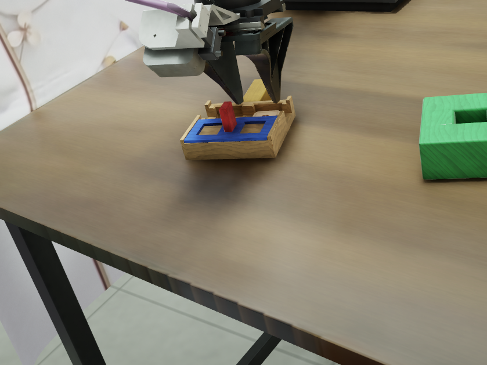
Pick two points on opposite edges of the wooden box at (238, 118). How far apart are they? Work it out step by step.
Real span ≈ 9.8 cm
Edge pixels: (193, 120), (294, 117)
Span in pixels = √((294 - 193)² + (120 - 117)²) = 101 px
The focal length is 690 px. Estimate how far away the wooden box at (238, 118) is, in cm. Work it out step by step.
Depth = focal length · real span / span in pixels = 690 · 9.8 / 101 = 67.0 cm
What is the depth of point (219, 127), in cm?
65.7
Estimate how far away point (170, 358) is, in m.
1.47
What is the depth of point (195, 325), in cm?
153.6
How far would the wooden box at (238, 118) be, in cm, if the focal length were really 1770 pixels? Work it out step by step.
Depth = focal length · real span / span in pixels = 1770 · 9.8 / 101 = 171.7 cm
